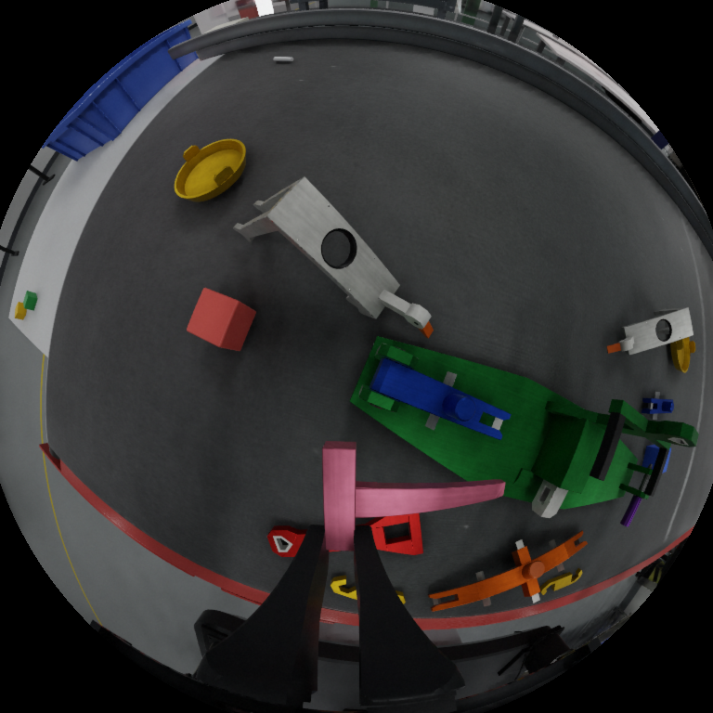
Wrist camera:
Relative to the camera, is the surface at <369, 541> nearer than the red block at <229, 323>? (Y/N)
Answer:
Y
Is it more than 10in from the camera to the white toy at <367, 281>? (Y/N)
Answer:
N
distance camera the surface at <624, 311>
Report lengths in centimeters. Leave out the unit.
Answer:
20.1
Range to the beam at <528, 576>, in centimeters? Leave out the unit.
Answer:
13.9
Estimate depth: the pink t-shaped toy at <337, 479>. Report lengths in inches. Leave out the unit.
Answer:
3.4
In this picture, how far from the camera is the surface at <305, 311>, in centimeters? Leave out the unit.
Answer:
20.6
